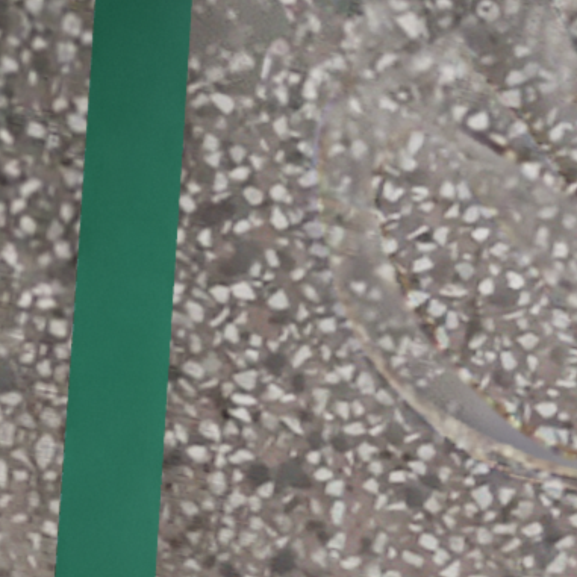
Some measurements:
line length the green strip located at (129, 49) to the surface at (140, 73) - 0.4cm
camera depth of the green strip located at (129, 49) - 17.8cm
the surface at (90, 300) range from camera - 17.3cm
